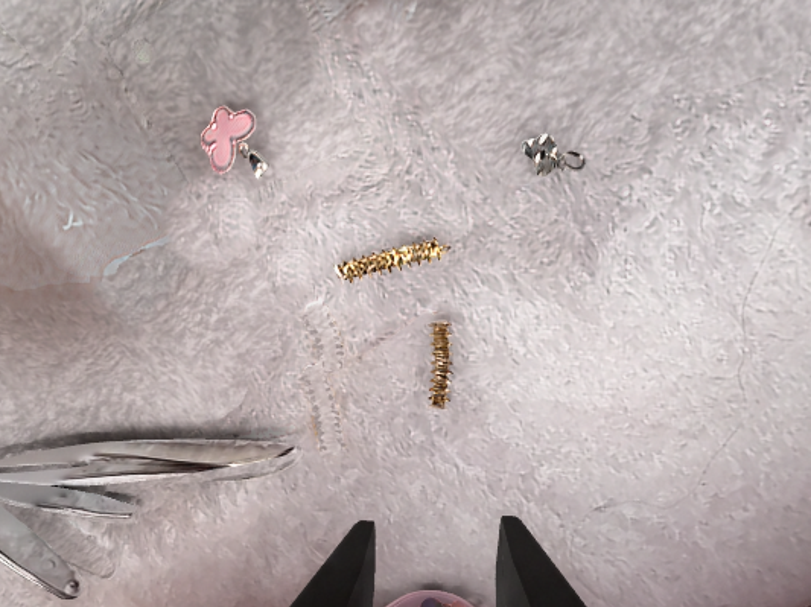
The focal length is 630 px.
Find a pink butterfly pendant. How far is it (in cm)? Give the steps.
Location: (222, 117)
Edges: (210, 159), (240, 111)
Size in pixels = √((240 − 210)² + (159 − 111)²) = 57 px
Real size ≈ 1.3 cm
Depth = focal length × real size ÷ size in pixels = 630 × 1.3 ÷ 57 = 14.4 cm
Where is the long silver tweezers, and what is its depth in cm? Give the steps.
Location: (172, 455)
Edges: (133, 441), (136, 480)
Size in pixels = √((136 − 133)² + (480 − 441)²) = 39 px
Real size ≈ 1.1 cm
Depth = focal length × real size ÷ size in pixels = 630 × 1.1 ÷ 39 = 17.8 cm
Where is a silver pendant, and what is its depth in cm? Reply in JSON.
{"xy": [543, 143], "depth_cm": 14.0}
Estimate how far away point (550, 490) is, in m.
0.179
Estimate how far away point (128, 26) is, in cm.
13.5
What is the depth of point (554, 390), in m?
0.170
